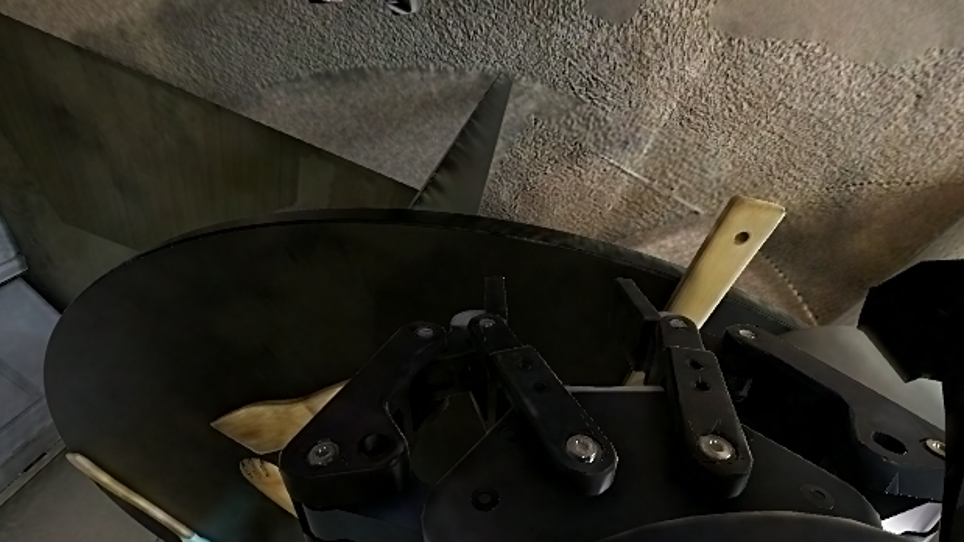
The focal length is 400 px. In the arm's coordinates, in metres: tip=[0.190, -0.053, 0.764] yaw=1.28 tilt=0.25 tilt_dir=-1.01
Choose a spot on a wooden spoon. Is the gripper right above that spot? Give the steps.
Wooden spoon: pixel (723, 263)
Where the gripper would land: (572, 55)
Gap right in the picture ≈ 0.084 m
Gap up in the picture ≈ -0.006 m
Picture right, in the arm's axes = (cos(yaw), sin(yaw)) = (cos(1.28), sin(1.28)) = (0.287, 0.958)
Picture up, in the arm's axes = (-sin(yaw), cos(yaw)) = (-0.958, 0.287)
Move = gap right × picture right + gap up × picture up = 0.084 × (0.287, 0.958) + (-0.006) × (-0.958, 0.287) = (0.030, 0.079) m
Goal = tip + move = (0.190, -0.053) + (0.030, 0.079) = (0.220, 0.026) m
Length of the move = √(0.030² + 0.079²) = 0.085 m
Lined up (within 0.02 m)? 0.085 ≥ 0.02, so no
